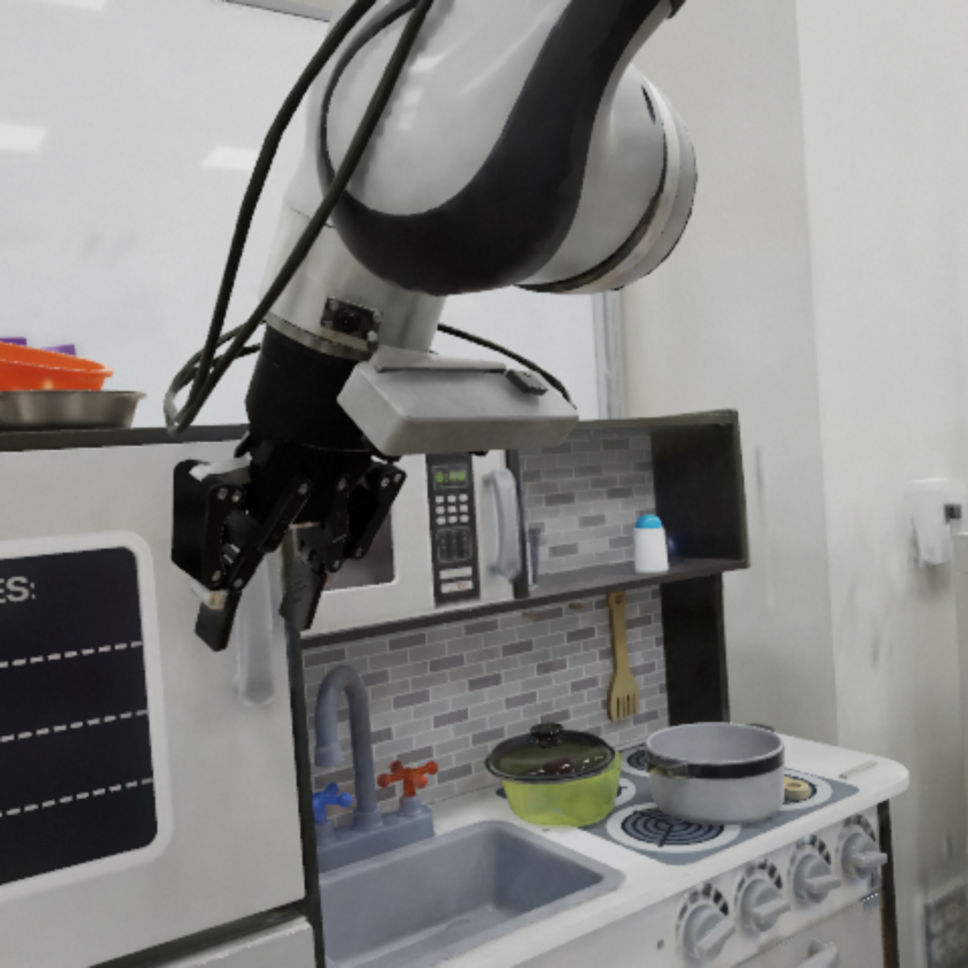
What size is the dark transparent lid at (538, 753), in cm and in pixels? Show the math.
Actual size ≈ 11.6 cm
Edges: (490, 753), (614, 753)
Size in pixels = 614 − 490 = 124 px
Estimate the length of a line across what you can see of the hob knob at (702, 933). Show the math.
Actual size ≈ 4.2 cm
Edges: (689, 953), (719, 910)
Size in pixels = √((719 − 689)² + (953 − 910)²) = 52 px
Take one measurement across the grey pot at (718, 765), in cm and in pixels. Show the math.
Actual size ≈ 12.1 cm
Edges: (649, 773), (783, 773)
Size in pixels = 783 − 649 = 134 px
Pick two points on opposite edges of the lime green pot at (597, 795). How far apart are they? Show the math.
Actual size ≈ 10.0 cm
Edges: (512, 811), (618, 784)
Size in pixels = √((618 − 512)² + (811 − 784)²) = 109 px
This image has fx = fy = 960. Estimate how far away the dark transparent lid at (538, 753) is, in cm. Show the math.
Depth = focal length × actual size / size in pixels = 960 × 11.6 / 124 = 89.8 cm
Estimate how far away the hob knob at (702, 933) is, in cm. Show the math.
Depth = focal length × actual size / size in pixels = 960 × 4.2 / 52 = 77.5 cm
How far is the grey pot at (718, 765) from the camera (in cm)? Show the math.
Depth = focal length × actual size / size in pixels = 960 × 12.1 / 134 = 86.7 cm
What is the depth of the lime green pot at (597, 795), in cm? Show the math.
Depth = focal length × actual size / size in pixels = 960 × 10.0 / 109 = 88.1 cm
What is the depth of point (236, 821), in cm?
55.0
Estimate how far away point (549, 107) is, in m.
0.28
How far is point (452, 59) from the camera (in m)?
0.28
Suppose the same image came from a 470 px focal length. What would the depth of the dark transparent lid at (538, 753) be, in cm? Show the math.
Depth = focal length × actual size / size in pixels = 470 × 11.6 / 124 = 44.0 cm
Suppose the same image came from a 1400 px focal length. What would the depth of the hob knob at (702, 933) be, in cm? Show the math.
Depth = focal length × actual size / size in pixels = 1400 × 4.2 / 52 = 113.1 cm
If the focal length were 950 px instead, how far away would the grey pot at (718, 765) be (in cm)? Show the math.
Depth = focal length × actual size / size in pixels = 950 × 12.1 / 134 = 85.8 cm
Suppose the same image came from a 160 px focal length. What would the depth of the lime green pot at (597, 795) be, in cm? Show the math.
Depth = focal length × actual size / size in pixels = 160 × 10.0 / 109 = 14.7 cm
